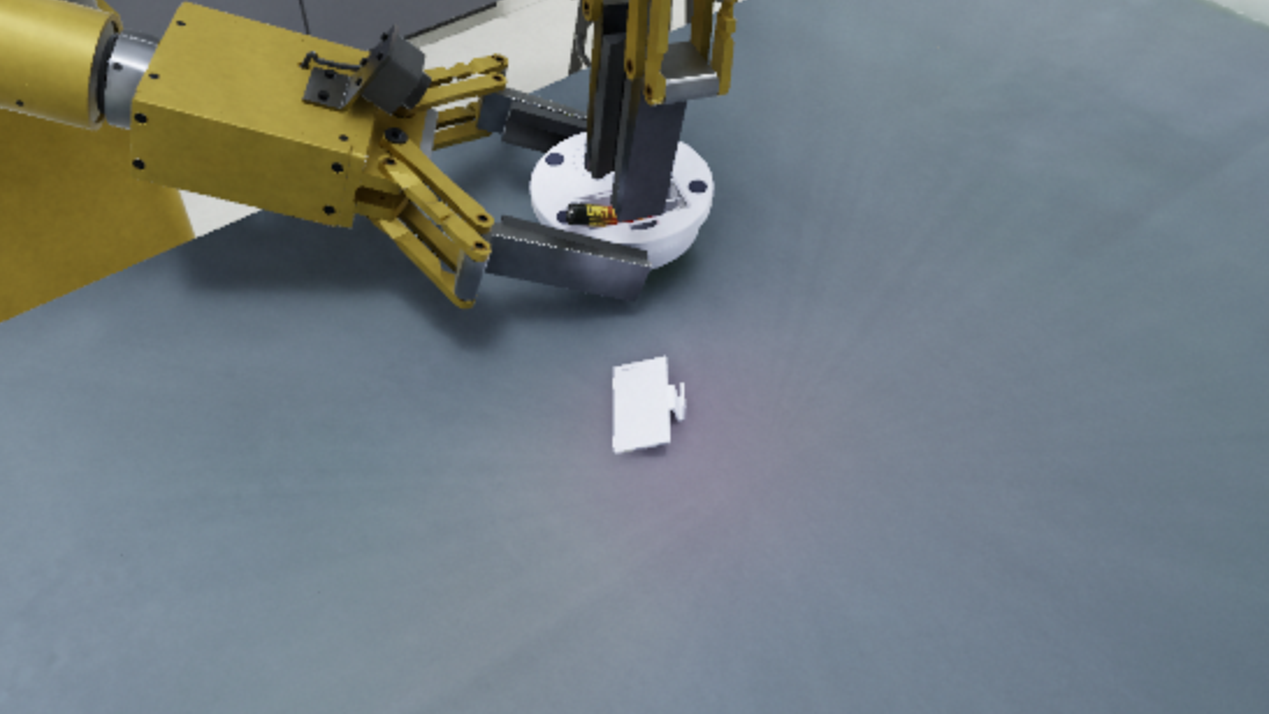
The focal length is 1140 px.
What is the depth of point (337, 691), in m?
0.39
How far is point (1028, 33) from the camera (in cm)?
70.3
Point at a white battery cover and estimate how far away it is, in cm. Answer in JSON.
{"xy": [634, 404], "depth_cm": 48.1}
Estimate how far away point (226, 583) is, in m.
0.42
